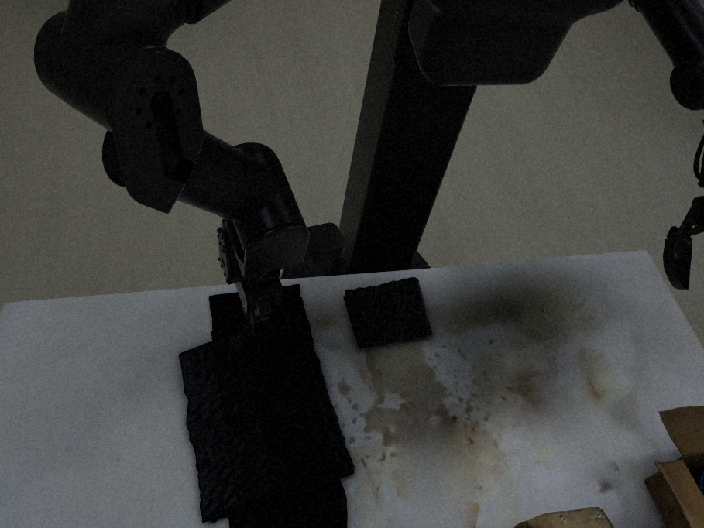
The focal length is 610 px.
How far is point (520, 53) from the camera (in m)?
0.755
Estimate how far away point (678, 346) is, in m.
1.086
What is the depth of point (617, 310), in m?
1.121
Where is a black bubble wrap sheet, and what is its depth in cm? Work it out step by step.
Location: (271, 433)
Edge pixels: (227, 336), (272, 494)
Span in the image = √((272 - 227)² + (494 - 336)²) = 164 px
Real span ≈ 25.3 cm
Distance = focal length × real span / span in the image = 610 × 25.3 / 164 = 94.1 cm
